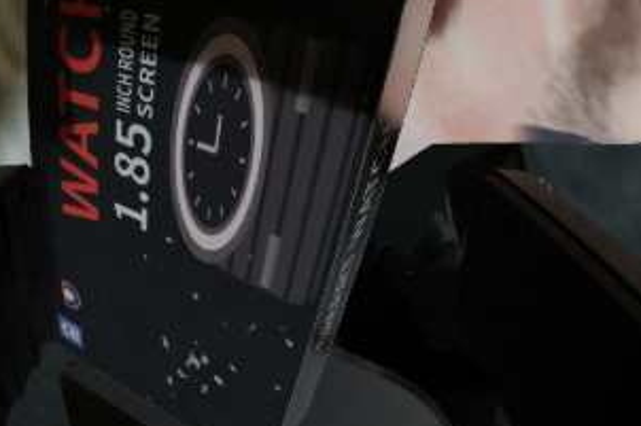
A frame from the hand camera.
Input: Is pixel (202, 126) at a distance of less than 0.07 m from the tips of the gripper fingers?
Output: yep
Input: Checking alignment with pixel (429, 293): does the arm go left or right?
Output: right
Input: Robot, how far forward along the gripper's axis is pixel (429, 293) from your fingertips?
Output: 0.314 m
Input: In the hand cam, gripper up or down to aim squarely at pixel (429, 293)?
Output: down
